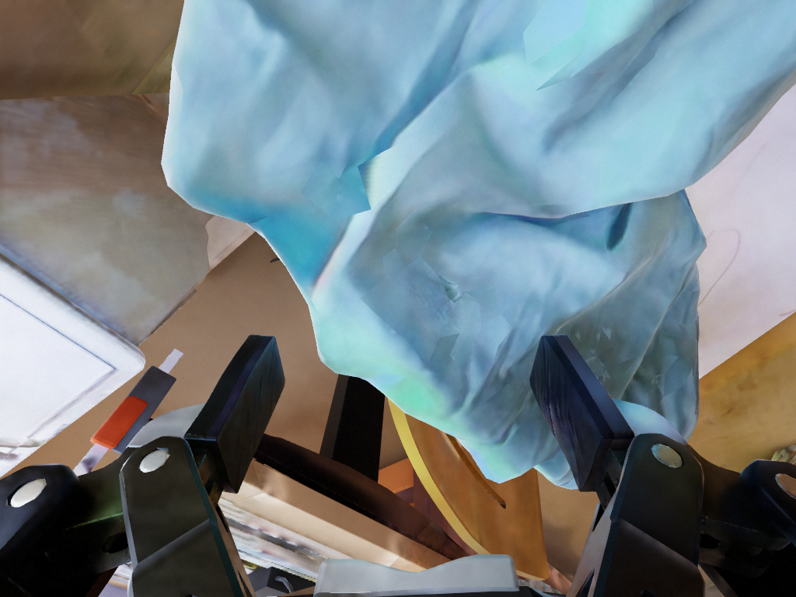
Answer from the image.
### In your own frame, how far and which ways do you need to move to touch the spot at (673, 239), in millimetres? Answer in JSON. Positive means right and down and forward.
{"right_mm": 114, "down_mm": -18, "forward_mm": 42}

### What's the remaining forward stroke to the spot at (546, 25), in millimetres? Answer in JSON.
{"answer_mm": 12}

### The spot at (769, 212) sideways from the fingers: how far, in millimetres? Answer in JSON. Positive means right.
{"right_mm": 220}

